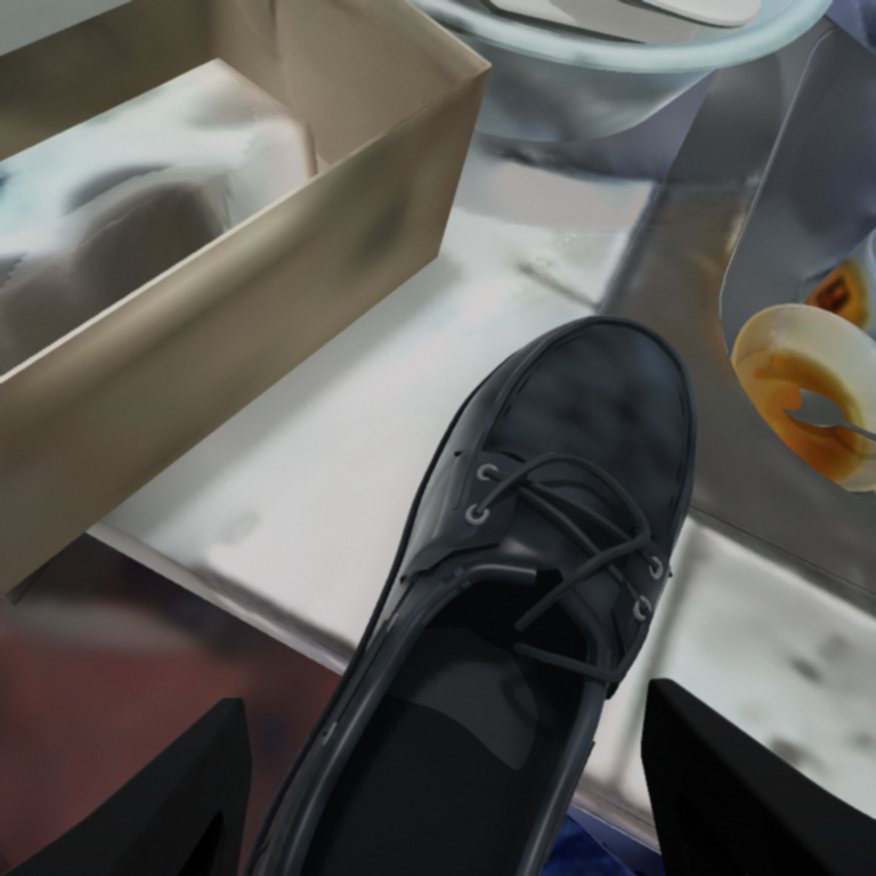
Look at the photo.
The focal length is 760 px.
fingertips to the black shoe at pixel 527,603 along approach axis (millimetres): 142
wrist-cam fingertip alignment to the surface at 354,19 (millimetres): left 29 / up 112
the surface at 167,205 relative to gripper (millimetres): left 94 / up 49 / forward 201
the black shoe at pixel 527,603 left/right from fingers (millimetres): right 34
side shift to align with the surface at 513,525 (millimetres): right 23
